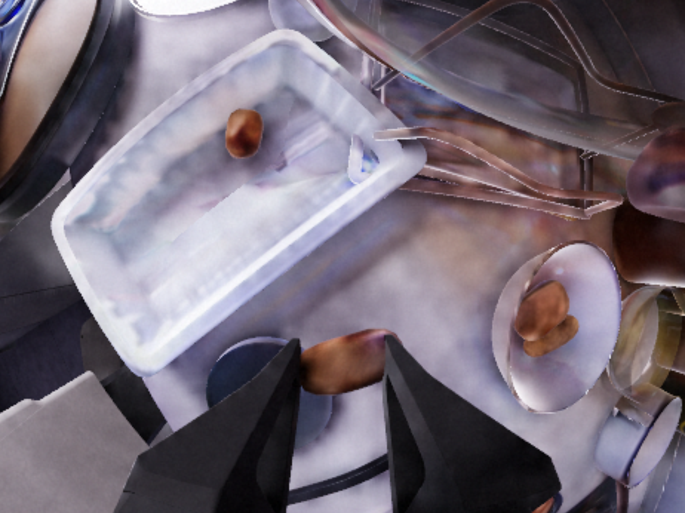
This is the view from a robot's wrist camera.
### Tool tip moves 20 centimetres along its heading. Still short of the glass jar at (664,300) afterwards?
no

### Where's the glass jar at (664,300) relative to the claw, left or right?
Right, I think.

### Are the jaws nearer the black ladle or the white tray at (190,229)?
The white tray is the closer one.

